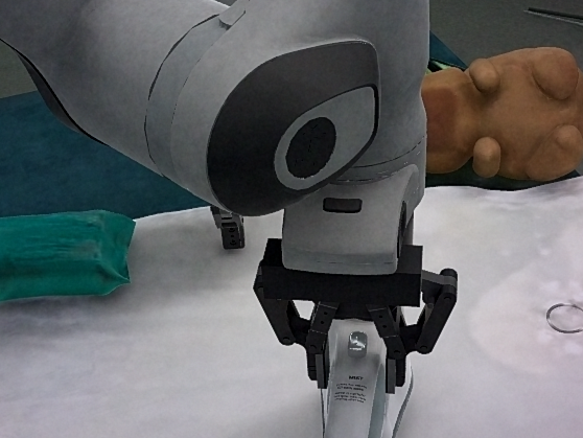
The estimated distance from the brown plush animal at (528, 128) to the point at (372, 424) is 42 cm.
The teal wet wipes pack at (82, 270) appears at a camera distance of 96 cm.
The camera is separated from the brown plush animal at (528, 128) by 104 cm.
From the lens, the point at (448, 148) is about 105 cm away.
The depth gap between the point at (372, 424) and the farther point at (194, 243) is 30 cm.
From where the picture was taken, the point at (116, 10) is about 53 cm away.
The distance between the lens and the point at (439, 318) is 68 cm.
